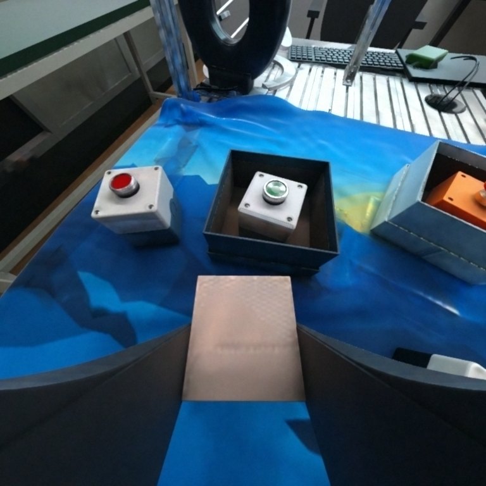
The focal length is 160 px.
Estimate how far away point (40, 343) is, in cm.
18.8
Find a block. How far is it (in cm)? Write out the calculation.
Pixel: (229, 367)
Edge pixels: (189, 338), (298, 338)
Apparent span = 298 - 189 = 109 px
Actual span ≈ 5.8 cm
Depth = focal length * actual span / apparent span = 160 * 5.8 / 109 = 8.5 cm
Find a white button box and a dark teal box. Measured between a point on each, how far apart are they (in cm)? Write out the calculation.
White button box: at (263, 204), depth ≈ 18.6 cm
Dark teal box: at (243, 261), depth ≈ 21.6 cm
Difference across the image ≈ 7.5 cm
Depth difference = 21.6 - 18.6 = 3.0 cm
Total distance = sqrt(difference across the image^2 + depth difference^2) = sqrt(7.5^2 + 3.0^2) = 8.1 cm
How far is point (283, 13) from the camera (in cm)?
30.7
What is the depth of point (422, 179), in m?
0.210
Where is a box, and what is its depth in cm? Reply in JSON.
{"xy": [440, 261], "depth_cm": 22.6}
